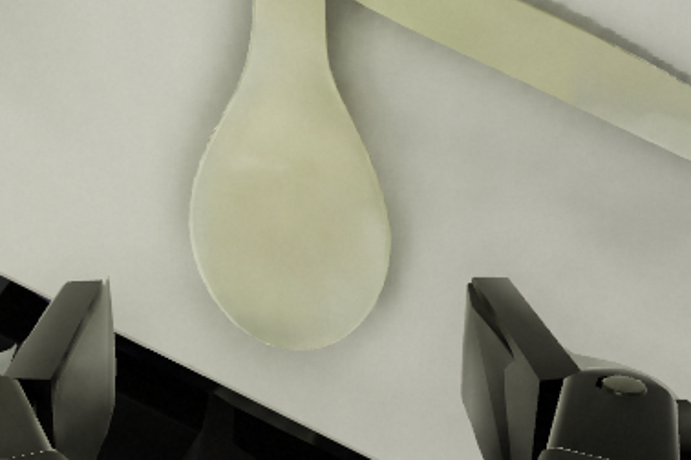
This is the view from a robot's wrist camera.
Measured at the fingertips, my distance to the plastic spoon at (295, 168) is four centimetres.
